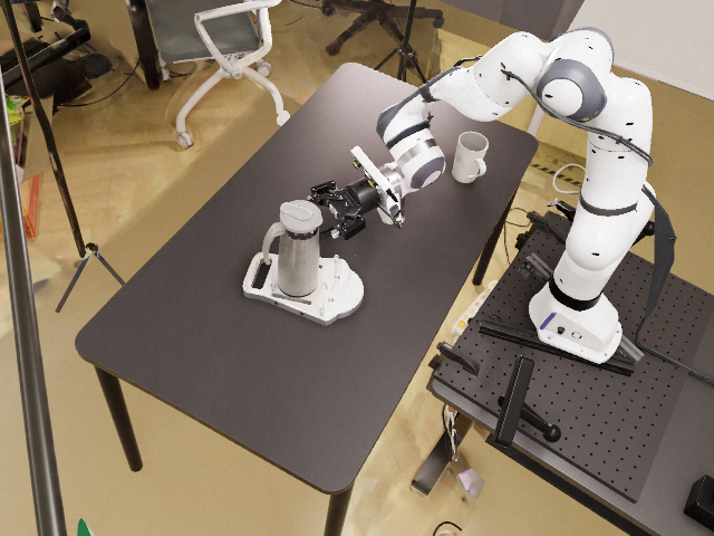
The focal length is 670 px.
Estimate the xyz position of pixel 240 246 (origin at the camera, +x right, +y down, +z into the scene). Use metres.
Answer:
(-0.290, -0.054, 1.681)

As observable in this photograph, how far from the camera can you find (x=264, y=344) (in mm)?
1511

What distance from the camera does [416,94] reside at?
54.17 inches

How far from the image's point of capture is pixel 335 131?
1.99m

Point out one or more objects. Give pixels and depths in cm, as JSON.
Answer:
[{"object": "white mug", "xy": [471, 152], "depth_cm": 180.4}, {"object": "flat white slab", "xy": [333, 299], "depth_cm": 158.2}, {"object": "silver thermos flask", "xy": [291, 247], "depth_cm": 144.6}]

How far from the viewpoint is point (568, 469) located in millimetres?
1415

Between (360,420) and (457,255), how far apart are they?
538 millimetres

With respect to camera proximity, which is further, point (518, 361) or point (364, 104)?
point (364, 104)

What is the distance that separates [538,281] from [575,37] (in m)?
0.70

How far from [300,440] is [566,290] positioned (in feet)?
2.15

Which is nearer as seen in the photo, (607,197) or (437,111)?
(607,197)

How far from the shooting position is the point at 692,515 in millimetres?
1360

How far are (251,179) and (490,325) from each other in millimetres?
754

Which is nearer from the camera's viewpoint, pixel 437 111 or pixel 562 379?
pixel 562 379

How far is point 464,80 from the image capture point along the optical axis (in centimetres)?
126.4

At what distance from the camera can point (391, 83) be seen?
85.20 inches

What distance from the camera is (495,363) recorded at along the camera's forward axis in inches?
60.60

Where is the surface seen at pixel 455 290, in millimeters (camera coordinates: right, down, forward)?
(245, 57, 1659)
